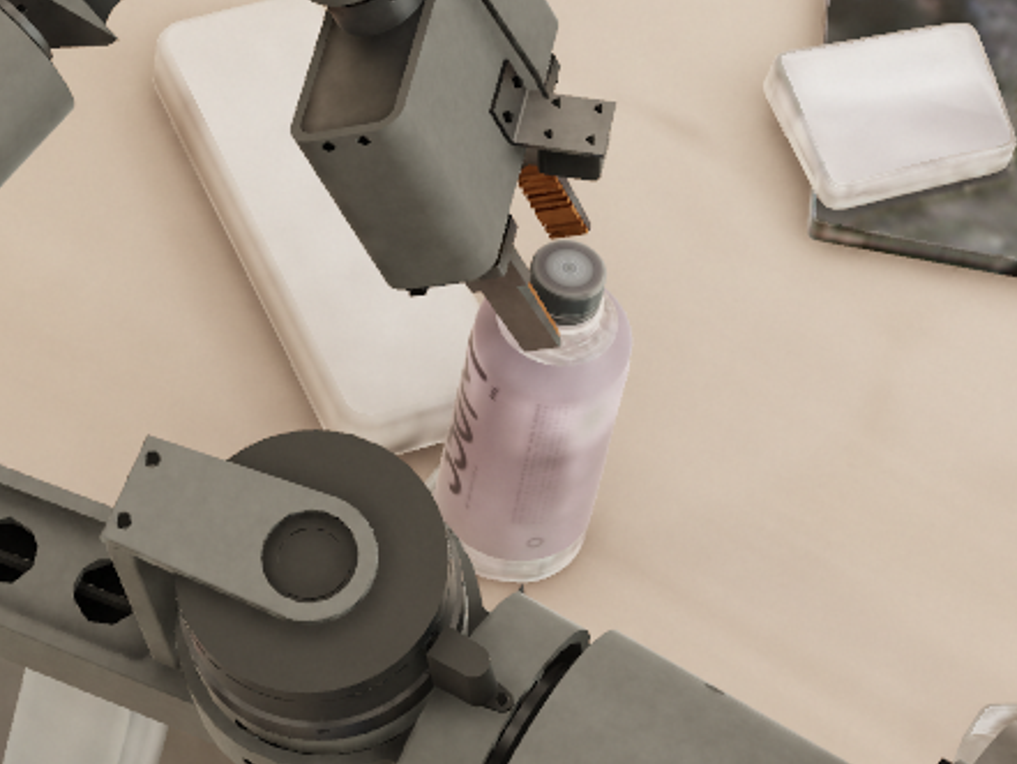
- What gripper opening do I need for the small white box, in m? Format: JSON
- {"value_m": 0.10}
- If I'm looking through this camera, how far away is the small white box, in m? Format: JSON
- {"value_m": 2.09}
